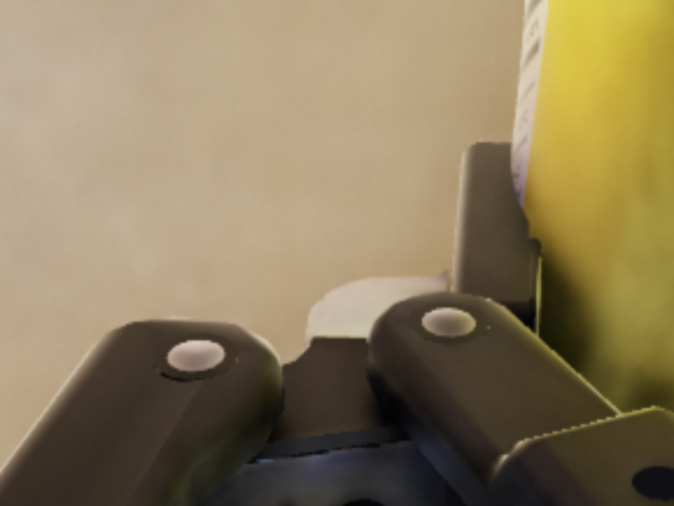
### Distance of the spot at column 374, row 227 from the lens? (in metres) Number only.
0.209

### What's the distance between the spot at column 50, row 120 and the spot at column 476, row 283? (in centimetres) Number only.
9.6

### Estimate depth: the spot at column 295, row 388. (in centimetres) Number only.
12.2

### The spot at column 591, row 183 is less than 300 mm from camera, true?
Yes.

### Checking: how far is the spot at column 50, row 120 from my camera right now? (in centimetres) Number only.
21.1

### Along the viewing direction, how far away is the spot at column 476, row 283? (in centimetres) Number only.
13.1

